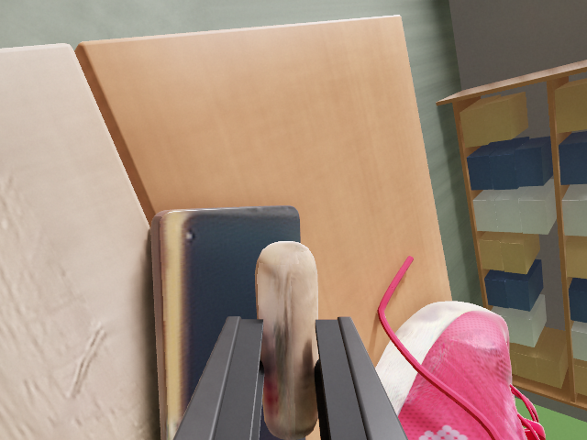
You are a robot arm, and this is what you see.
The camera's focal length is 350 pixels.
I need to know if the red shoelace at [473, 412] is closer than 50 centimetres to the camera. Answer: Yes
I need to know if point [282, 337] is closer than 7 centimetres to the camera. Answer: No
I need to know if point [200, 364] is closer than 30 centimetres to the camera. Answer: Yes
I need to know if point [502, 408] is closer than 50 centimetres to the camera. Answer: Yes
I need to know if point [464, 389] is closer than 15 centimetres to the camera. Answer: No
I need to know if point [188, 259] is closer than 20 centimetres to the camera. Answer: Yes
